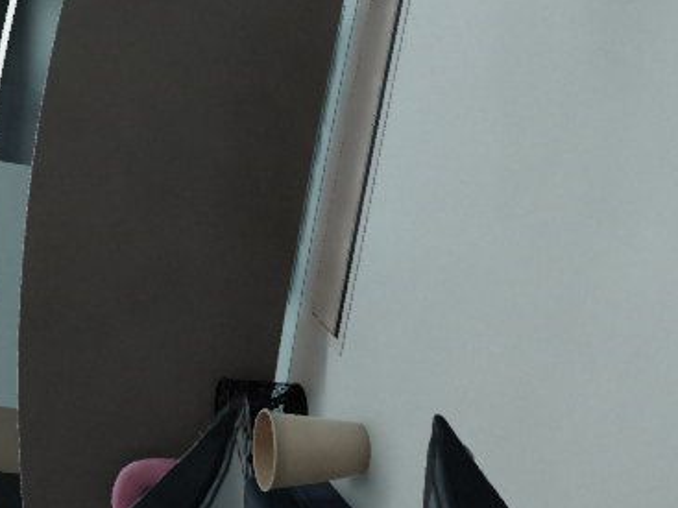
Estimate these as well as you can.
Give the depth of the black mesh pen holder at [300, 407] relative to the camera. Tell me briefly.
692 mm or so.
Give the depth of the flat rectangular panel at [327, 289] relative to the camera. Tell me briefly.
671 mm or so.
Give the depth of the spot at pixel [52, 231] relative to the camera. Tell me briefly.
622 mm or so.
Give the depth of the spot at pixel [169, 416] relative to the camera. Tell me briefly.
720 mm or so.
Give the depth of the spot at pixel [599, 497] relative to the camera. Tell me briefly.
280 mm or so.
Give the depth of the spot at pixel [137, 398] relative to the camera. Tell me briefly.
700 mm or so.
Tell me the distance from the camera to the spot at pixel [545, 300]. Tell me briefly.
Estimated at 341 mm.
